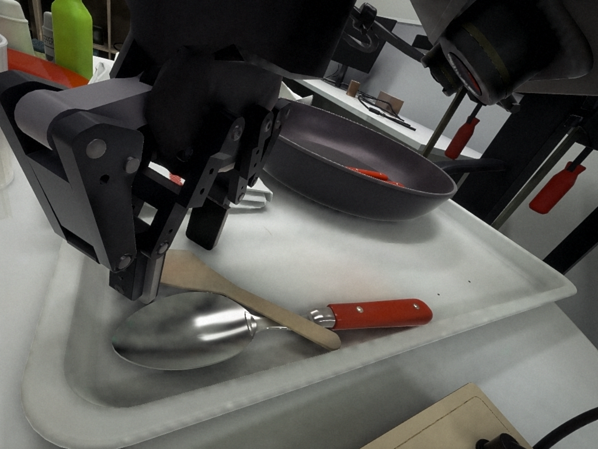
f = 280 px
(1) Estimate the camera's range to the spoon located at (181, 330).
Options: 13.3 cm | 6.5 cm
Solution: 13.3 cm
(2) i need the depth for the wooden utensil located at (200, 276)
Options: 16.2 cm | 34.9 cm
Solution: 16.2 cm
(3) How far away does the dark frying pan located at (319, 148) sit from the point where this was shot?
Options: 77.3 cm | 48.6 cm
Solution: 48.6 cm
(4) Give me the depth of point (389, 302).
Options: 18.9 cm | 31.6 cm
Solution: 18.9 cm
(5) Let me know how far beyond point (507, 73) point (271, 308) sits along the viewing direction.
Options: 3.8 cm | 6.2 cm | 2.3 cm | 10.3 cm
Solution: 10.3 cm
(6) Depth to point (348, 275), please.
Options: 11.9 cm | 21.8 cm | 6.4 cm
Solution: 21.8 cm
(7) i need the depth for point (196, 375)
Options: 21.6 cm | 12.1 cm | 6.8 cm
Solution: 12.1 cm
